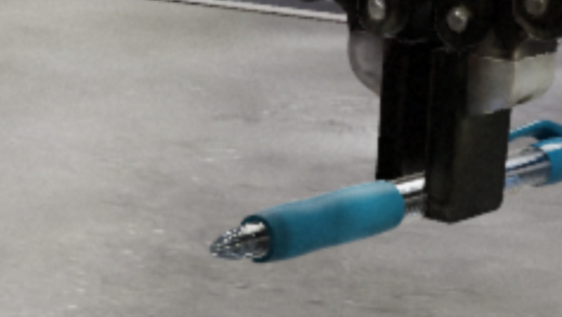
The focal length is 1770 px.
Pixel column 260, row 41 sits 86.2 centimetres from the camera.
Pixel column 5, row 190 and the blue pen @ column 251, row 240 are 29.7 centimetres apart.
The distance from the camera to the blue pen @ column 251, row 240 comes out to 34.0 centimetres.
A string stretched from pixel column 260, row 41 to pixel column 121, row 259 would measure 31.8 centimetres.
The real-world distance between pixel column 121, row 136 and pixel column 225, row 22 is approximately 21.8 centimetres.
